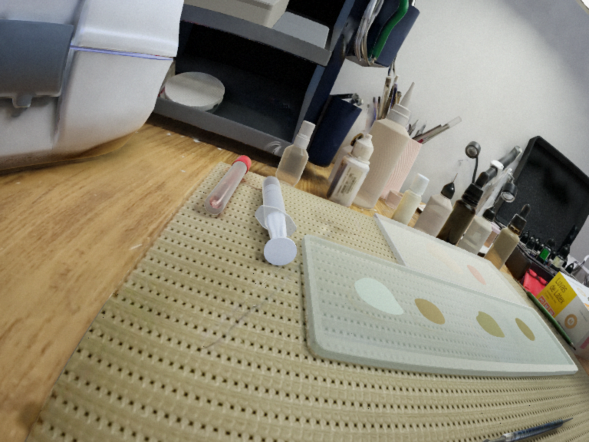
Estimate the camera's range to the round whitish disc near (204, 99). In centimetres, please. A rough figure will do.
It's 32 cm away.
Estimate the camera's range to the spot at (307, 371). In centimetres, please. A rough figure will do.
It's 11 cm away.
Estimate the camera's range to the spot at (258, 198). In centimetres, please. A rough figure will do.
It's 24 cm away.
